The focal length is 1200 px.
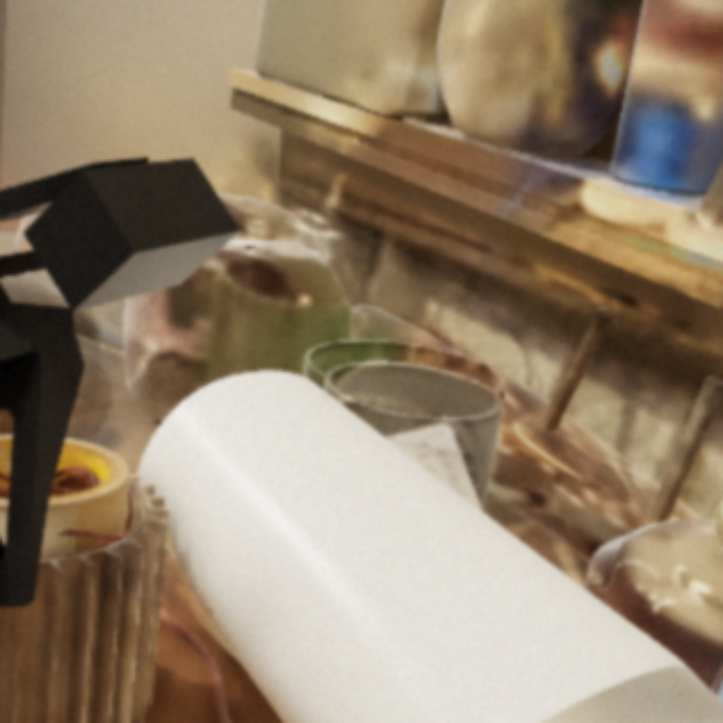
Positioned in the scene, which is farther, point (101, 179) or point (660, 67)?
point (660, 67)

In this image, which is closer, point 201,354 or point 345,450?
point 345,450

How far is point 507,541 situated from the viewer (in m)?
0.487

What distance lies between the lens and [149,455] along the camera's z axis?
543mm

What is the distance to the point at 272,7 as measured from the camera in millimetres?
1351

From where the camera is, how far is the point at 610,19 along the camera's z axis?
80.6 centimetres

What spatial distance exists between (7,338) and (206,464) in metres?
0.201

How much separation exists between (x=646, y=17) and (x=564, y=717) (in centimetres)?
43.6

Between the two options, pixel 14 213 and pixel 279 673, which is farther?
pixel 279 673

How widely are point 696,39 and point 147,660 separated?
48.2 cm

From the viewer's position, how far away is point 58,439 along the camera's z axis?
34.4cm

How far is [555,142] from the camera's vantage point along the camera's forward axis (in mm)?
841

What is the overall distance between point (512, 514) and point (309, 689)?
1.385 ft

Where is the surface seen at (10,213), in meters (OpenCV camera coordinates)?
(-0.085, -0.036, 0.289)

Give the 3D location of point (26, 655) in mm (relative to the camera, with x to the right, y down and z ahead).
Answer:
(-129, 113, 452)

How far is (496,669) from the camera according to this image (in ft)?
1.310

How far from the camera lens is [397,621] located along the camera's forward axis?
1.381ft
